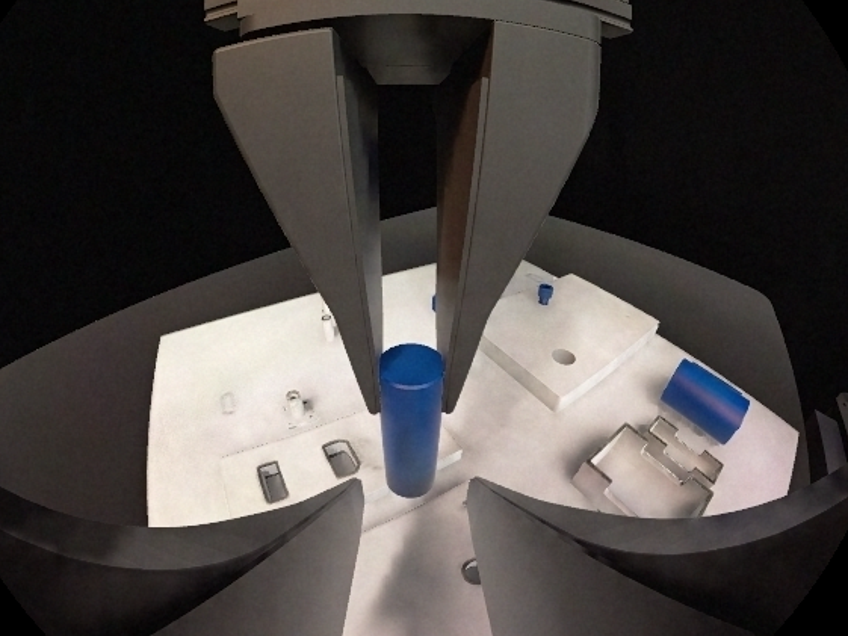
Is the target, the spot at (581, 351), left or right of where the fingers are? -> right
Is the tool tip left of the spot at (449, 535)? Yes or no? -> yes
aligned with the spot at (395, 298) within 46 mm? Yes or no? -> yes
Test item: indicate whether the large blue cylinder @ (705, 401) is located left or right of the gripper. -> right
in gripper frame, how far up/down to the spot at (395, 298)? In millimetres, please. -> down 25 mm
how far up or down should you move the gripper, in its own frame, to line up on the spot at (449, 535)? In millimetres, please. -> down 49 mm
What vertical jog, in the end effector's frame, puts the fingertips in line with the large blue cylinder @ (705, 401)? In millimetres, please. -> down 25 mm
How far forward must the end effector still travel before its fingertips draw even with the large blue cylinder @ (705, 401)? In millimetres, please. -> 50 mm
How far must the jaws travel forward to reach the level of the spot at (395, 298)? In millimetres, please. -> 221 mm
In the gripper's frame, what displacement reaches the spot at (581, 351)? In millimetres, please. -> right 116 mm, down 26 mm and forward 122 mm
